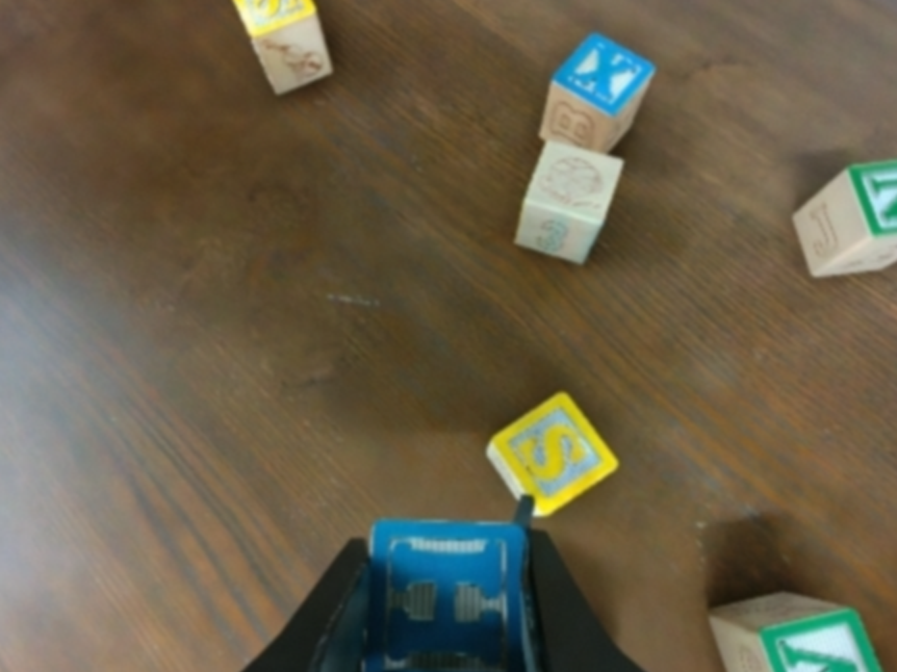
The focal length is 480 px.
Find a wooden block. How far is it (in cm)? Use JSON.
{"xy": [550, 469], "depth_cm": 15.5}
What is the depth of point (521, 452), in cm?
15.7
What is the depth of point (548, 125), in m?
0.21
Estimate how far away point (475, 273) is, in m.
0.21
